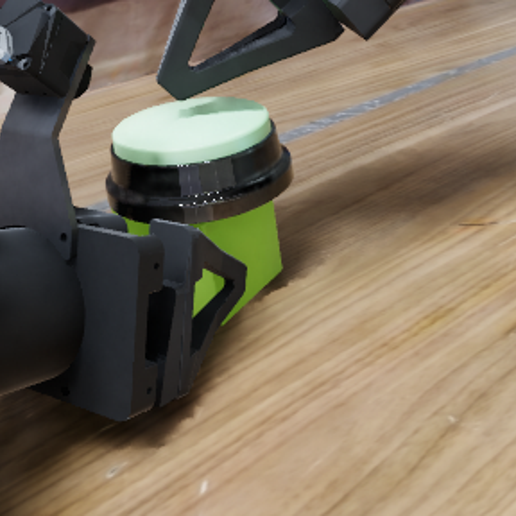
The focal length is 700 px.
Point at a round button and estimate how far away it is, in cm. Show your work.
Position in the image: (206, 180)
Opposite edges: (111, 160), (291, 160)
Size in the image = 291 - 111 = 180 px
True size ≈ 8.0 cm
Distance from the camera = focal length × true size / size in the image = 700 × 8.0 / 180 = 31.1 cm
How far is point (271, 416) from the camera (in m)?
0.27
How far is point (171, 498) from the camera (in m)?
0.24
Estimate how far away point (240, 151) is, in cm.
29.8
